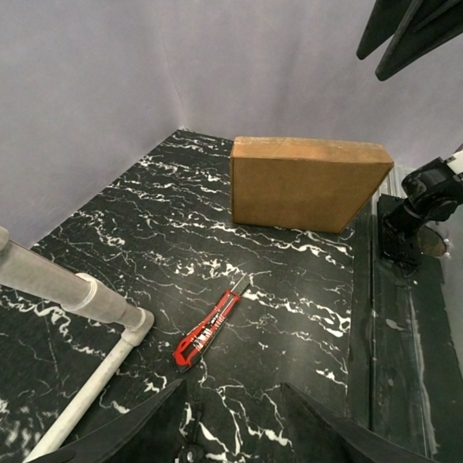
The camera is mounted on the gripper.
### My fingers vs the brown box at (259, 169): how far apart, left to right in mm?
49 millimeters to the right

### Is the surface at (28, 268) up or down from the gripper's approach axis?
up

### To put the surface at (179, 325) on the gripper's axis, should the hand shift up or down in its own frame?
down

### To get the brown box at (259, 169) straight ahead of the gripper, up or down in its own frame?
up

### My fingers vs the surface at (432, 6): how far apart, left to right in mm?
161 millimeters to the right

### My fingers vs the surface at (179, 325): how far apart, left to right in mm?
96 millimeters to the left

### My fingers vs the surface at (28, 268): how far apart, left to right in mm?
146 millimeters to the left

